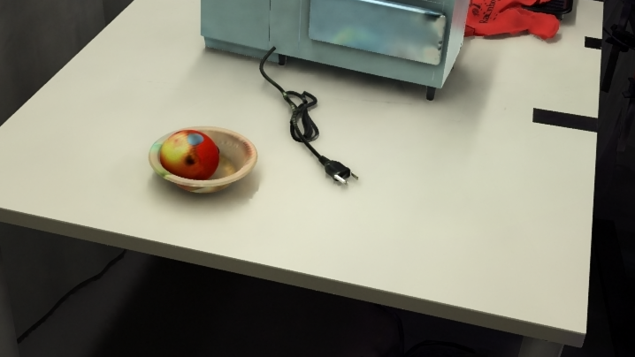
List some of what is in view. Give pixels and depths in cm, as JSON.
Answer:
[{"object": "black power cord", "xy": [332, 168], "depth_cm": 142.8}, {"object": "light blue toaster oven", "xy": [386, 23], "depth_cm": 156.6}, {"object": "red shirt", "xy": [490, 3], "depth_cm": 191.4}]

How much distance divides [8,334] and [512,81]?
0.974 meters

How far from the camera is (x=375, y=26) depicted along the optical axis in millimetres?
1576

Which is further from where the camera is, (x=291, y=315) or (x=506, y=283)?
(x=291, y=315)

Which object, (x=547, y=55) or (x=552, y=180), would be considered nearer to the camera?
(x=552, y=180)

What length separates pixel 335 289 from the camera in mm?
1253

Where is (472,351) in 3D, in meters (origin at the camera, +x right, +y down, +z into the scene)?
(0.370, 0.412, 2.223)

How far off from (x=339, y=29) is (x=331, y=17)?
2.5cm

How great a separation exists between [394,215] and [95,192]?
43.2cm

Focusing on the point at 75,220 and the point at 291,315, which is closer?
the point at 75,220

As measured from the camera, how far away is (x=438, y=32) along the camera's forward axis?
1545 millimetres

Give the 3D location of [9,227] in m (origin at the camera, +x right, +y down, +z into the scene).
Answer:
(-0.655, 0.105, 2.028)

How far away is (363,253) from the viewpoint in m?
1.292

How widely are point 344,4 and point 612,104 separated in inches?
77.28

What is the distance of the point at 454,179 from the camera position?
57.06 inches

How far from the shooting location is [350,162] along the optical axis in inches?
57.96

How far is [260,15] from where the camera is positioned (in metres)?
1.654

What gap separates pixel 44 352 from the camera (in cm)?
217.4
